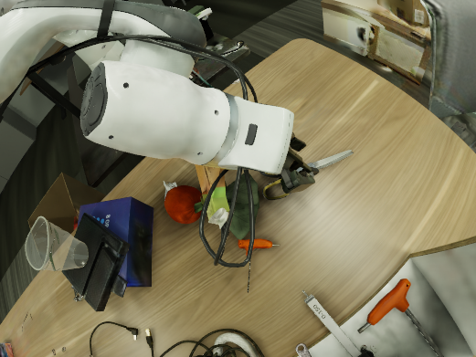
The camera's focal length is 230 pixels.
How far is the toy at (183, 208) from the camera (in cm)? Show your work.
Real size ≈ 7.1 cm
Edge pixels: (183, 185), (183, 223)
Size in the image = 223 − 185 = 38 px
Depth = focal length × real size / size in the image = 230 × 7.1 / 38 = 43.0 cm
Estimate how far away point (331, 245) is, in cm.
34.4
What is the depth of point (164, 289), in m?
0.412
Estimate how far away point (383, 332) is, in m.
0.236
